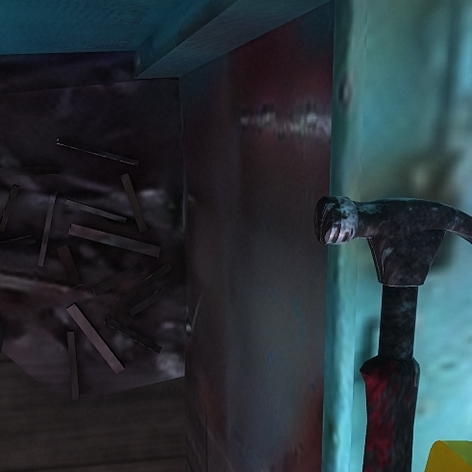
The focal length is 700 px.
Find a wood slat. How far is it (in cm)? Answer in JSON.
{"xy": [122, 160], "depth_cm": 114.1}
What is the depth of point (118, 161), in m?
1.145
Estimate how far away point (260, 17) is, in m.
0.596
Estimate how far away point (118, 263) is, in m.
1.183
